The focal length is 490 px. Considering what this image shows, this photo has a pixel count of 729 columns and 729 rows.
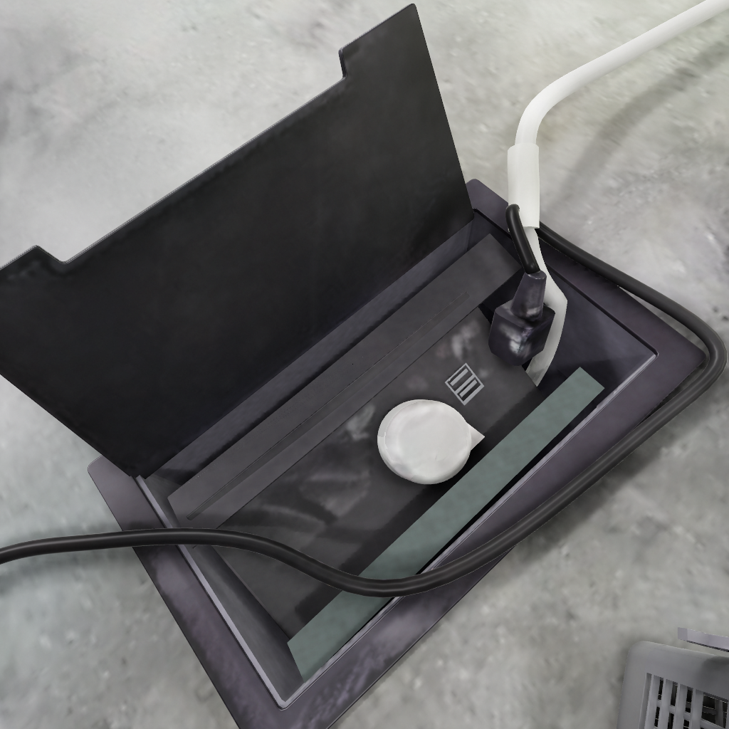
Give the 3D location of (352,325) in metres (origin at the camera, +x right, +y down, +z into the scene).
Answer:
(-0.006, -0.020, 0.251)

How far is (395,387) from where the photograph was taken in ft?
0.728

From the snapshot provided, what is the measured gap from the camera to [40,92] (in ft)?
1.014

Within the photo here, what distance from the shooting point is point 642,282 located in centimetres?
21.4

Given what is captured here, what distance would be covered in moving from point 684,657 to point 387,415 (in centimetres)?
12.4

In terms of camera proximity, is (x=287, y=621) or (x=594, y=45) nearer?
(x=287, y=621)

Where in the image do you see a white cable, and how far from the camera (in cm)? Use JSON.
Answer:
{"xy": [596, 68], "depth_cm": 24.5}

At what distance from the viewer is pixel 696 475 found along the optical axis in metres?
0.189

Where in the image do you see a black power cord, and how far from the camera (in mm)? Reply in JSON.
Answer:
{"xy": [663, 416], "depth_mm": 191}

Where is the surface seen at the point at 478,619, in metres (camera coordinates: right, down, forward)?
(0.041, 0.091, 0.176)

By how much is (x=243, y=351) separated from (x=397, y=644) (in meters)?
0.127

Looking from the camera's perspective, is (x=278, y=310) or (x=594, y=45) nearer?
(x=278, y=310)

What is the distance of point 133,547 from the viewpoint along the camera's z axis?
19.3cm

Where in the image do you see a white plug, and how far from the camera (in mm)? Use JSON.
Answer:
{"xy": [423, 432], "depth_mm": 203}

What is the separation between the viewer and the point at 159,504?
0.664ft

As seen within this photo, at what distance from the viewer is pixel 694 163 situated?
0.816 feet

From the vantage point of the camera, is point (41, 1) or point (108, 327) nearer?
point (108, 327)

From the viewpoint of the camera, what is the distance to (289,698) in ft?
0.573

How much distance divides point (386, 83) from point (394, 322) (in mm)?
98

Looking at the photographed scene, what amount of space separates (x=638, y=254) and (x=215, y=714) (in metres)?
0.256
